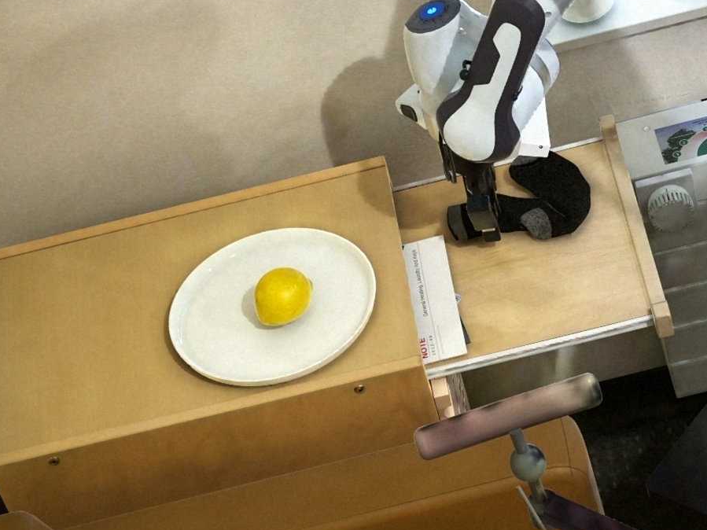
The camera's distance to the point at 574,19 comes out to 3.3 m.
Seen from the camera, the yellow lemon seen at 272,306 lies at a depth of 3.0 m.
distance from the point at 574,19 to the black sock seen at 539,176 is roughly 0.2 m
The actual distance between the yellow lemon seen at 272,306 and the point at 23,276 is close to 0.4 m.
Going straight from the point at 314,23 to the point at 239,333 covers 0.4 m.
